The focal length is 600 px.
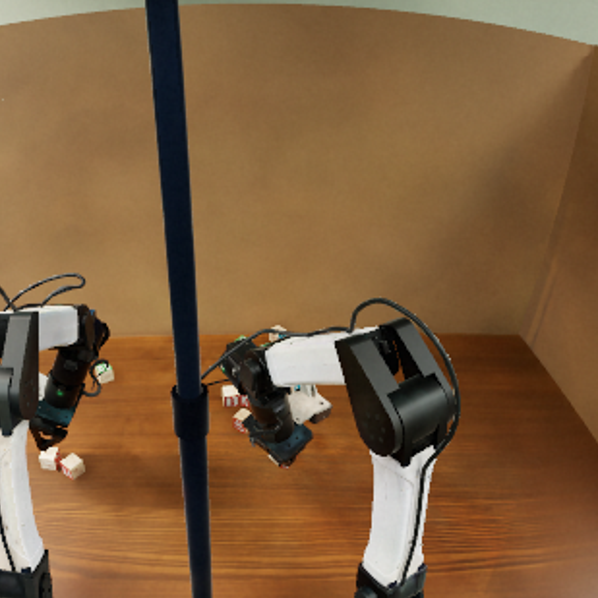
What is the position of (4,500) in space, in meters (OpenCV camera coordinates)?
(-0.336, 0.227, 0.604)

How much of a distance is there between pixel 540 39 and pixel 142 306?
3.431 feet

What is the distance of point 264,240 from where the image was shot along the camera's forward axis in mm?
1283

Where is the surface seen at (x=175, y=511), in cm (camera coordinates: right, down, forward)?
(-20.3, 35.5, 94.7)

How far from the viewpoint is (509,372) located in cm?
136.1

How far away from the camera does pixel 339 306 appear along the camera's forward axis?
1397 millimetres

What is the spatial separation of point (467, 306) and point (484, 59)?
586 millimetres

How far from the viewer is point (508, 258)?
1.383 metres

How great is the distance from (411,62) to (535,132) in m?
0.317

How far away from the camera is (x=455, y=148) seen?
48.25 inches

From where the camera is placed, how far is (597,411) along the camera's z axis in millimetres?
1197

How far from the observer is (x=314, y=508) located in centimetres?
98.3

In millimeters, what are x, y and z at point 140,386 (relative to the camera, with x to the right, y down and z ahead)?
(-330, 179, 1214)

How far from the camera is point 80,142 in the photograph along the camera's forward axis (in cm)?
110.8

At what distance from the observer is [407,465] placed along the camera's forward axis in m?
0.601
